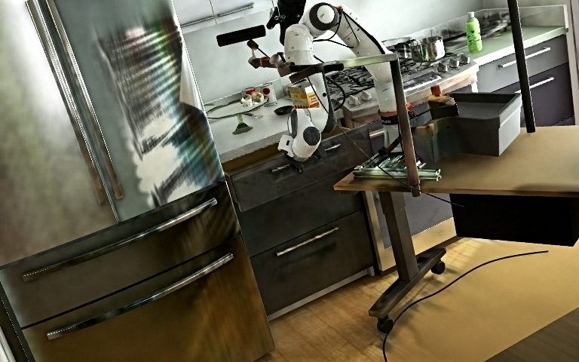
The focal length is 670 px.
Prompt: Depth comparison between the spot at pixel <454, 172> and the counter drawer located at <302, 268>: which is farther?
Response: The counter drawer located at <302, 268>

Prompt: What's the depth to the spot at pixel <50, 23>?
Response: 7 feet

Prompt: How far is the spot at pixel <552, 323> from me, looking through this camera?
Response: 9 feet

Prompt: Can you tell me whether the spot at pixel <420, 345> or the spot at pixel <497, 38> is closer to the camera?
Response: The spot at pixel <420, 345>

Prompt: Find the depth of the spot at pixel <110, 92>.
Response: 8 feet

Prompt: Camera distance of the spot at pixel <377, 236>?
Response: 11 feet

Prompt: Using depth, how far is the counter drawer located at <302, 268> from the spot at pixel <420, 345>?
Response: 2 feet

Prompt: need distance the spot at pixel <552, 323> to the spot at pixel <110, 92>
Response: 6 feet

